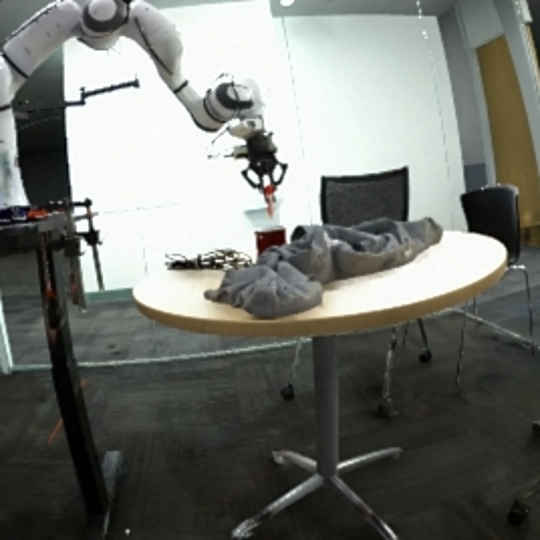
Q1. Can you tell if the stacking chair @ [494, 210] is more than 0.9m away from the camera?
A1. Yes

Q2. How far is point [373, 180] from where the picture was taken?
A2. 2.04m

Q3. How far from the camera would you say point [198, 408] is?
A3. 1.91m

